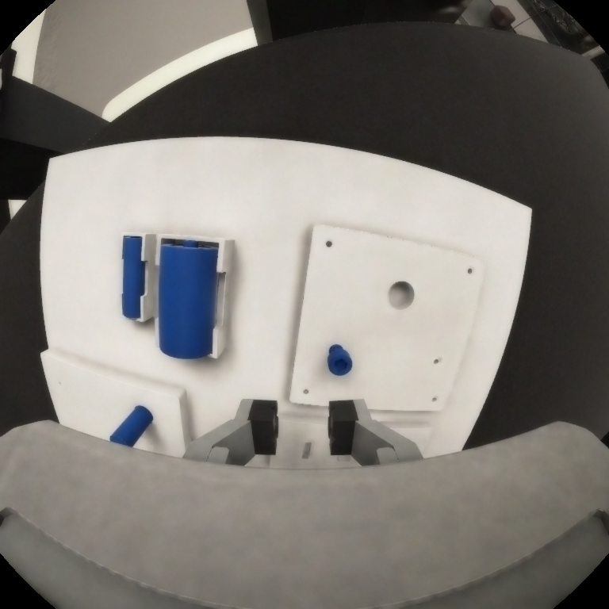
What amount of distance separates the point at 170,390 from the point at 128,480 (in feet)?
0.43

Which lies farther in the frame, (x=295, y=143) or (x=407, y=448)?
(x=295, y=143)

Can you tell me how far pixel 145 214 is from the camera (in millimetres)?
145

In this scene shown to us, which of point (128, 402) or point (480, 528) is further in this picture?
point (128, 402)

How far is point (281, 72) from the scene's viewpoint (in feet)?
0.43

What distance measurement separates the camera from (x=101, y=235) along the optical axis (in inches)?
5.78

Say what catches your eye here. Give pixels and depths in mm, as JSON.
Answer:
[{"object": "blue thick cylinder", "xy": [188, 331], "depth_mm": 129}, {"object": "blue short cylinder", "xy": [135, 431], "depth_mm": 140}, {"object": "blue small fastener", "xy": [337, 355], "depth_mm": 135}, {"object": "blue thin cylinder", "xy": [133, 270], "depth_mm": 138}]

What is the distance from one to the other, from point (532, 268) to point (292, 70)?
22.6 cm

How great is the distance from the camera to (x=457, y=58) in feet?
0.40

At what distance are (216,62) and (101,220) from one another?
136 mm

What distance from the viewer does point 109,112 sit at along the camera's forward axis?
0.60m

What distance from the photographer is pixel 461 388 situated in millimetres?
174

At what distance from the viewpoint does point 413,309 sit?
0.495ft

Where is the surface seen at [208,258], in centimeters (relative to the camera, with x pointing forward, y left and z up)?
(12.6, 4.7, 2.2)

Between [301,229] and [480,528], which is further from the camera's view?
[301,229]

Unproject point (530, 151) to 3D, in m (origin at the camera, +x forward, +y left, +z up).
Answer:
(0.137, -0.179, 0.121)

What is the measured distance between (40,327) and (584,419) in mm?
651

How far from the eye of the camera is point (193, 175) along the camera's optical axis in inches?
5.52
